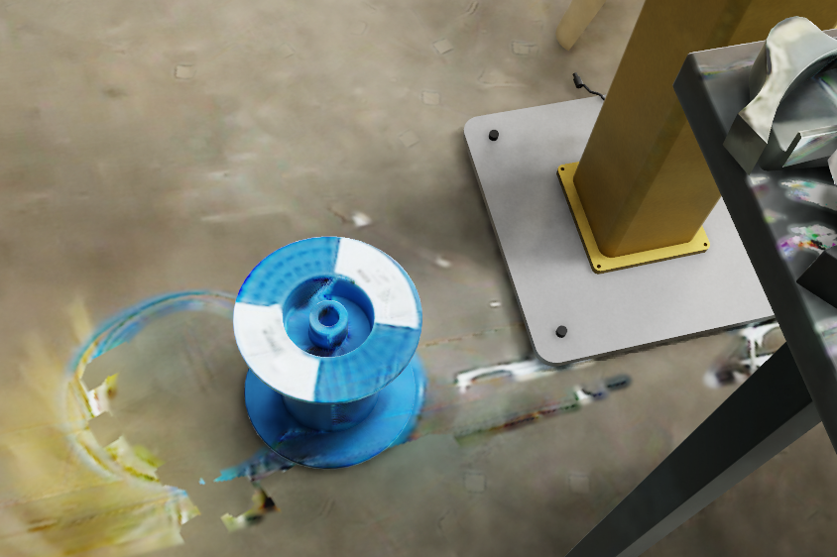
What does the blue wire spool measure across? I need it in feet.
0.7 ft
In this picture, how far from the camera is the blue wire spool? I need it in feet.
4.2 ft
